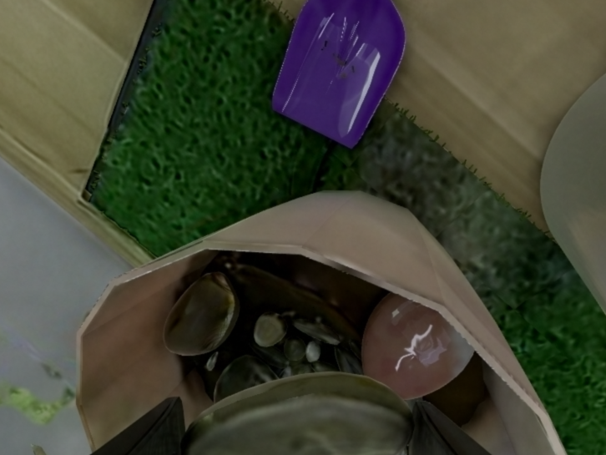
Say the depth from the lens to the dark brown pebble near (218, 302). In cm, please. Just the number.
19.8
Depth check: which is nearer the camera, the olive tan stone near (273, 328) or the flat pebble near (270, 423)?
flat pebble
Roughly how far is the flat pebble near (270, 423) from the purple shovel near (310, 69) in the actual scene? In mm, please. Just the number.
238
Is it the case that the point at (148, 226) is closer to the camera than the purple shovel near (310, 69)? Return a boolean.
False
